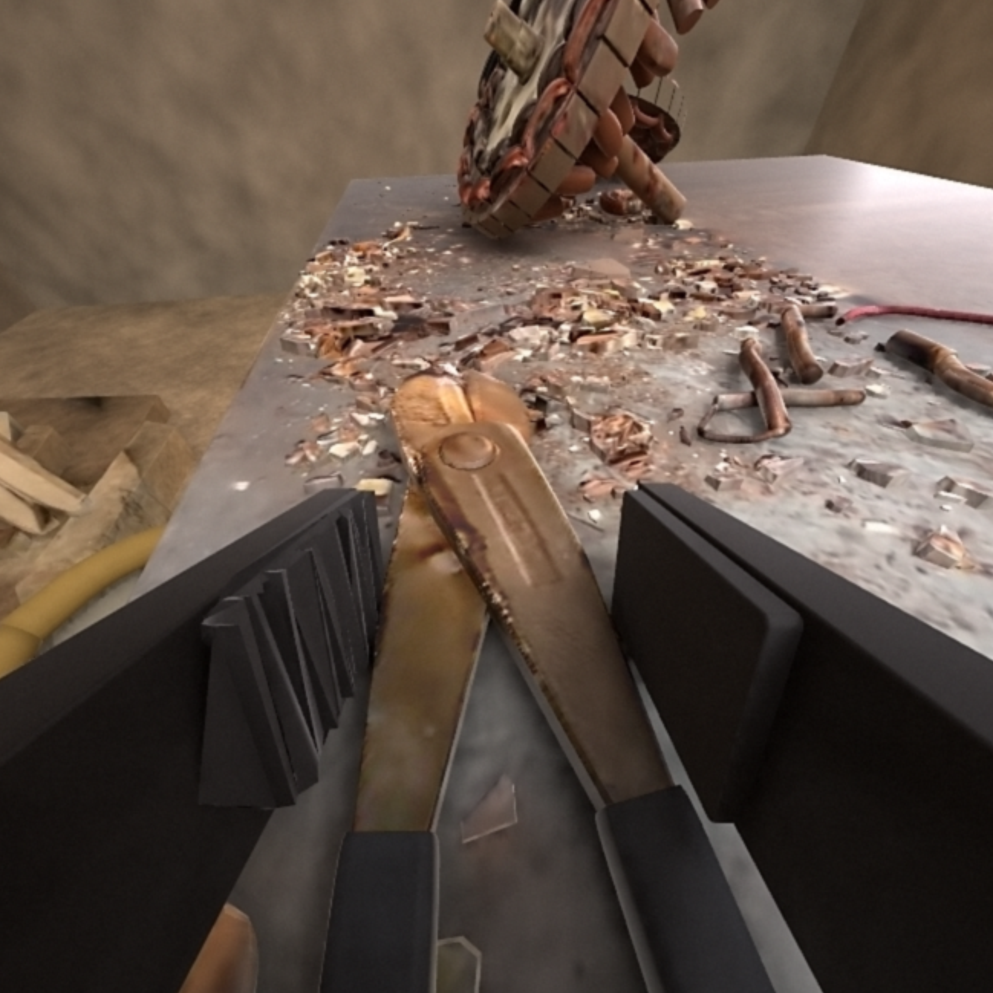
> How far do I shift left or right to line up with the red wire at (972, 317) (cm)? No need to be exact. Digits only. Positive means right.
20
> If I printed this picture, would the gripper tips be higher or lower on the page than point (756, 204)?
lower
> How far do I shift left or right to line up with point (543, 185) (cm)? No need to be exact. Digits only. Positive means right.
2
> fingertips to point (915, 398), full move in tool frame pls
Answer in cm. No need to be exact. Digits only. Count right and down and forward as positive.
[14, -3, 8]
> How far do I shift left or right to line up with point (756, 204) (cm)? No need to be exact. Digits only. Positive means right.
21
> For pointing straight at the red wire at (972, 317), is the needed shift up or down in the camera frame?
up
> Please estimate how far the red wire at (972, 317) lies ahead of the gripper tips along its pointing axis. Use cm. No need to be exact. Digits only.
13
